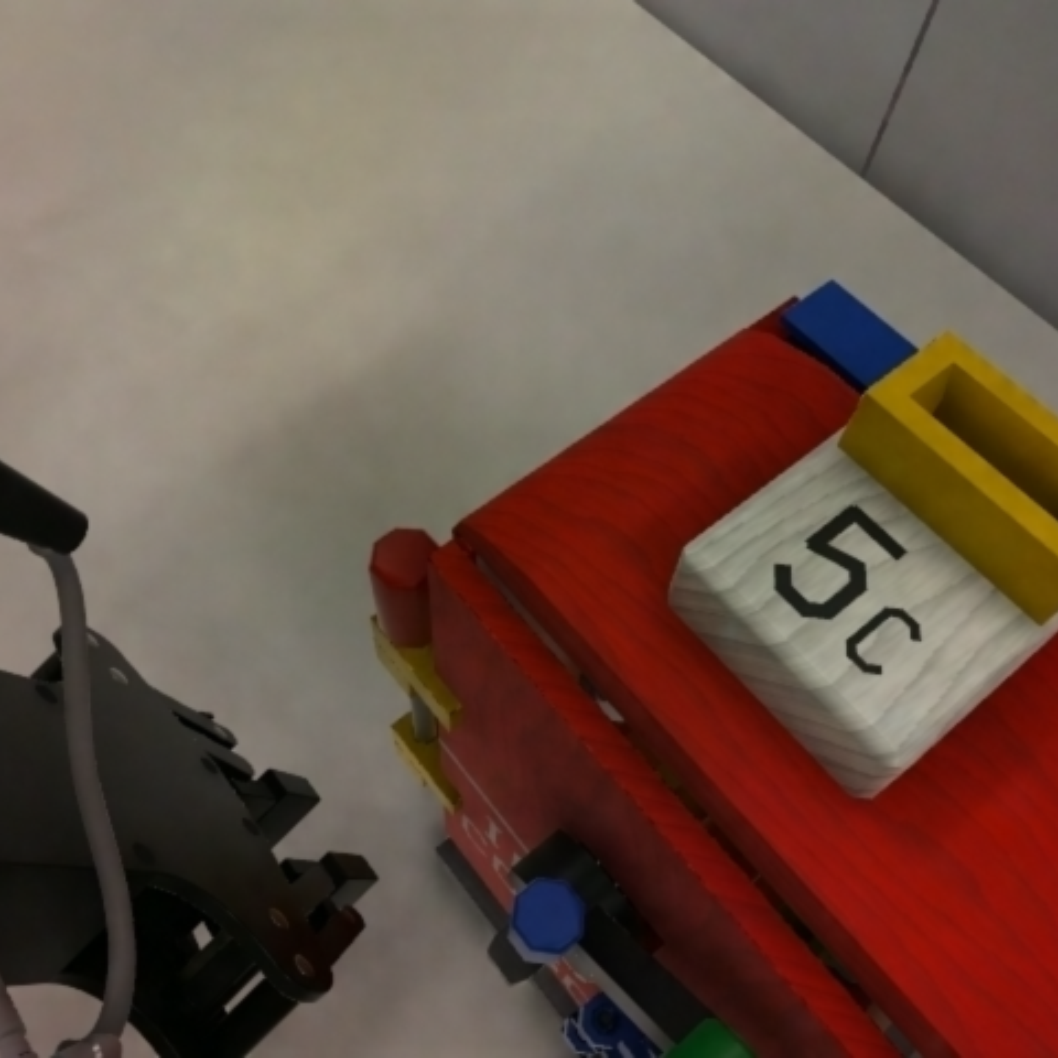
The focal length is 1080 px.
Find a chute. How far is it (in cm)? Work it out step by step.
Location: (962, 459)
Endpoints: (940, 537), (1051, 412)
Size in the image = sqrt((1051 - 940)**2 + (537 - 412)**2) = 167 px
True size ~ 2.2 cm
Distance from the camera = focal length * true size / size in the image = 1080 * 2.2 / 167 = 14.2 cm
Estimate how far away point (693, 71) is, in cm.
58.5
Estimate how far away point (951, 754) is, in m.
0.157
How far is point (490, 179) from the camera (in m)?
0.544
